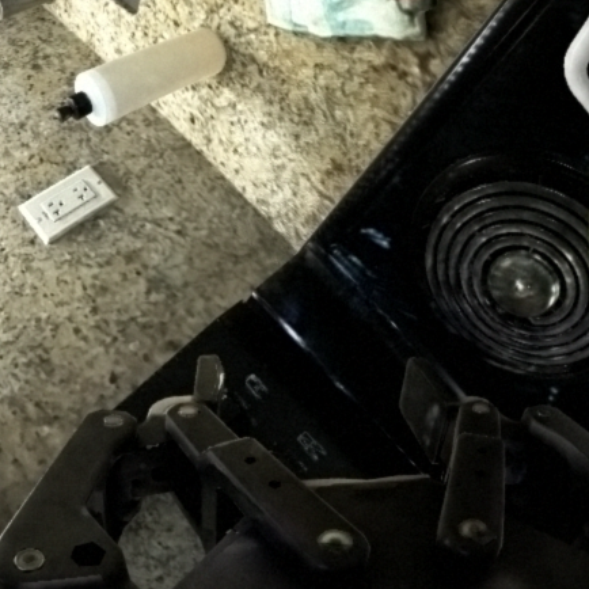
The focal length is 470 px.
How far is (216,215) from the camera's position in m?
0.618

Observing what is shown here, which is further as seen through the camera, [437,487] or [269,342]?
[269,342]

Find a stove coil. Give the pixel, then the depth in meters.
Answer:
(528, 292), 0.360 meters

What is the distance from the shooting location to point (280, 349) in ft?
1.502

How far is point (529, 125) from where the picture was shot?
29.5 centimetres

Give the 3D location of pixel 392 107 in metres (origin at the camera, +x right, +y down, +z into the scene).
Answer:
(0.097, -0.176, 0.416)

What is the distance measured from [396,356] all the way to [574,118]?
12.65 inches

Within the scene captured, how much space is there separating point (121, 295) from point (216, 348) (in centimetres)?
17.0

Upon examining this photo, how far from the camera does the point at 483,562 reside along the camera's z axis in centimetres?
6.6

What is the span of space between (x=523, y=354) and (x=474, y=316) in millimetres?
61

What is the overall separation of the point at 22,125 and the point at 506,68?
608 mm

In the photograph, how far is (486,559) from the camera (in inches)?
2.60

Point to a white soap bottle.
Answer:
[126,94]

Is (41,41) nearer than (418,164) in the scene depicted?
No

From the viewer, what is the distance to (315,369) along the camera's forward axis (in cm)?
50.3

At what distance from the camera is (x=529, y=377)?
42.7 centimetres

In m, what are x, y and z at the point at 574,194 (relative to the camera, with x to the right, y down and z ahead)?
(0.218, -0.075, 0.314)

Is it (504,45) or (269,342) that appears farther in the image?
(269,342)

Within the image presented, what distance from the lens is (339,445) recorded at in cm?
43.3
